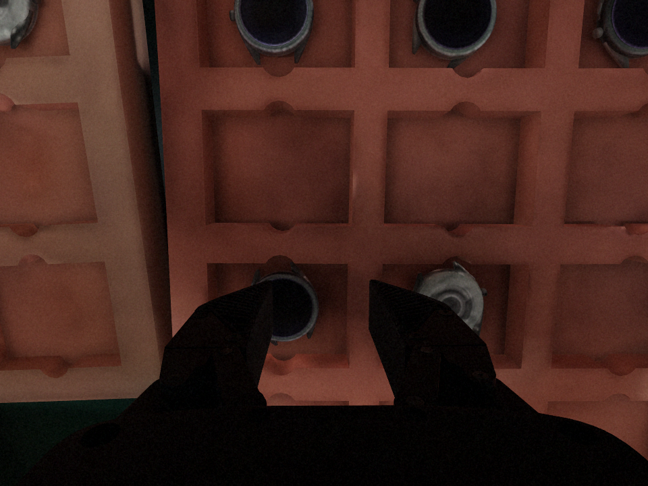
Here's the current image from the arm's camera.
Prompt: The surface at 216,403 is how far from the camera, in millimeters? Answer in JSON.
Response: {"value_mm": 103}

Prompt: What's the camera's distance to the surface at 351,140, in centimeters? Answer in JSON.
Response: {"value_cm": 20}

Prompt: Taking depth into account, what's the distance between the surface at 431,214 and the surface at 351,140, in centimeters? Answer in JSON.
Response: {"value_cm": 6}

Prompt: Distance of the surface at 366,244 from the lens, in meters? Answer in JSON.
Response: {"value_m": 0.19}

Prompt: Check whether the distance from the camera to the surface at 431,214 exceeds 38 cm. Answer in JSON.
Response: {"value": false}

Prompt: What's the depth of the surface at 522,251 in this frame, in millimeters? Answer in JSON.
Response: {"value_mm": 196}

